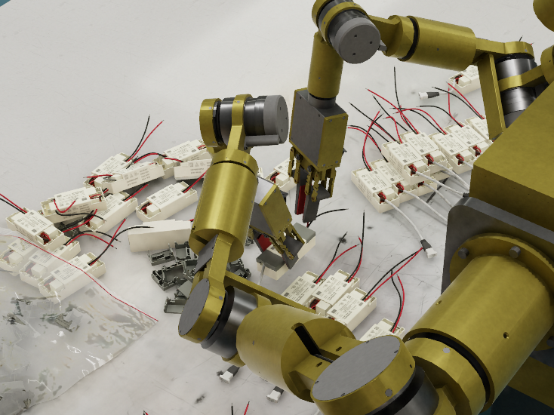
**Question:** Is the distance from the camera to the heaped driver at (62, 212) smaller than the distance from the camera to the spot at pixel (519, 392)?
**Answer:** no

**Question:** Quick check: how far is the spot at pixel (377, 410) from the heaped driver at (62, 212)?
**Answer:** approx. 1.01 m

**Question:** How far does the camera sit from the spot at pixel (180, 295)?
**Answer:** approx. 1.72 m

**Question:** The spot at pixel (370, 204) is it farther from camera than the spot at pixel (377, 410)?
**Answer:** yes

**Question:** Determine the distance from the spot at pixel (180, 295) to the spot at pixel (493, 30).
**Answer:** approx. 0.97 m

**Question:** Depth estimate for the spot at pixel (493, 30), please.
**Answer:** approx. 2.28 m

**Question:** which is nearer, the spot at pixel (184, 126) or the spot at pixel (379, 269)
**Answer:** the spot at pixel (379, 269)

